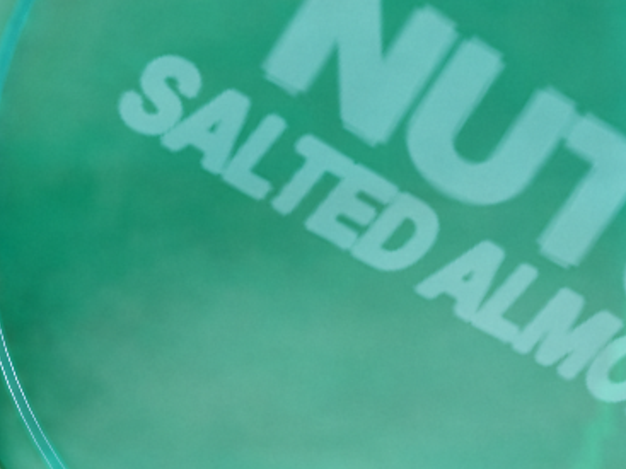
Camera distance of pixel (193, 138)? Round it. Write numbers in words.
three inches
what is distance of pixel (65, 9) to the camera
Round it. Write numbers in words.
three inches
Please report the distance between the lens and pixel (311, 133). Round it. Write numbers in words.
three inches
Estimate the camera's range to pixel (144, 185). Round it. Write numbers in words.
three inches
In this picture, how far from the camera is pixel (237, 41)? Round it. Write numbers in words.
three inches
